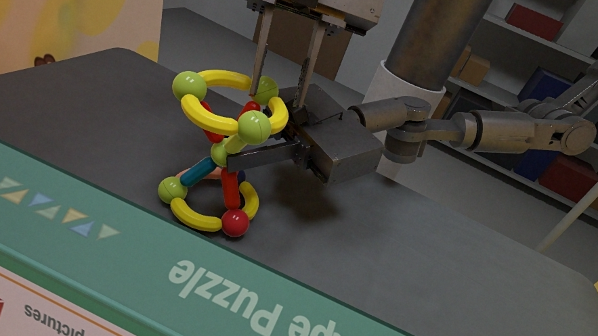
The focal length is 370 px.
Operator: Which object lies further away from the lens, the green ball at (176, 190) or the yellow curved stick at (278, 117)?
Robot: The green ball.
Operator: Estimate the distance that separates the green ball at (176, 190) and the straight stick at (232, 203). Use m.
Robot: Around 0.071 m.
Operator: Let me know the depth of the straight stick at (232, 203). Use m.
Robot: Around 0.436 m.
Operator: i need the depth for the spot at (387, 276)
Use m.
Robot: Around 0.479 m.
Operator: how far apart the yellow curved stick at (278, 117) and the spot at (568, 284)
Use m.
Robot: Around 0.567 m.
